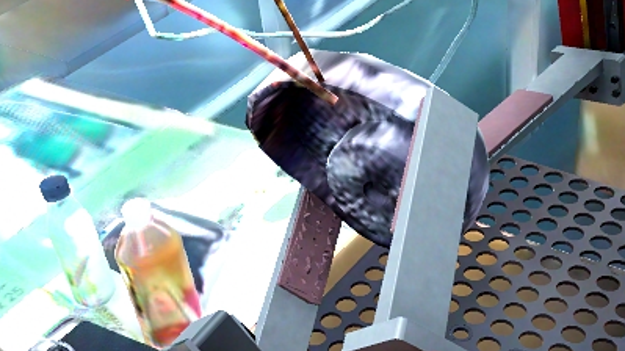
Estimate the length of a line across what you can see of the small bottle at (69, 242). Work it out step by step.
Physical size ≈ 5.0 cm
Endpoints: (53, 250), (96, 232)
Size in pixels = √((96 - 53)² + (250 - 232)²) = 47 px
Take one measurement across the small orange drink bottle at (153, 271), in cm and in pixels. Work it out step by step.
Physical size ≈ 6.6 cm
Endpoints: (123, 282), (187, 259)
Size in pixels = √((187 - 123)² + (282 - 259)²) = 68 px
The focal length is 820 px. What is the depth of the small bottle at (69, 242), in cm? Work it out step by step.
Depth = focal length × physical size / size in pixels = 820 × 5.0 / 47 = 87.2 cm
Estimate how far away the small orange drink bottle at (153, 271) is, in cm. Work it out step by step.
Depth = focal length × physical size / size in pixels = 820 × 6.6 / 68 = 79.6 cm
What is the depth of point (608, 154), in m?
0.964
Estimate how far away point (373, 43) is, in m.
1.378
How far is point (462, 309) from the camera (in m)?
0.570
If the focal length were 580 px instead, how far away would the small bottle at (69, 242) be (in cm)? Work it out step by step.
Depth = focal length × physical size / size in pixels = 580 × 5.0 / 47 = 61.7 cm
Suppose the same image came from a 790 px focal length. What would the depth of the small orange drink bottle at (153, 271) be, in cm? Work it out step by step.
Depth = focal length × physical size / size in pixels = 790 × 6.6 / 68 = 76.7 cm
